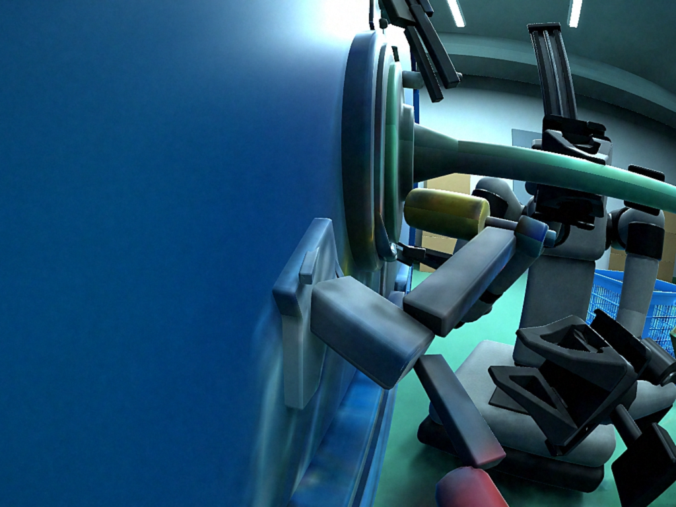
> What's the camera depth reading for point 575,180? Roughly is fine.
About 5 inches.
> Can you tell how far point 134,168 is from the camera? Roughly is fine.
Looks like 1 inch.
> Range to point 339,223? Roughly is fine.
It's about 4 inches away.
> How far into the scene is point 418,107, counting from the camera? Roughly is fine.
Around 46 inches.
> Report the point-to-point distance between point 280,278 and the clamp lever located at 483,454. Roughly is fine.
The distance is about 2 inches.
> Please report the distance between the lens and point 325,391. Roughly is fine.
The camera is 4 inches from point 325,391.
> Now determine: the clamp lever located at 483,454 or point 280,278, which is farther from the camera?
The farther one is point 280,278.
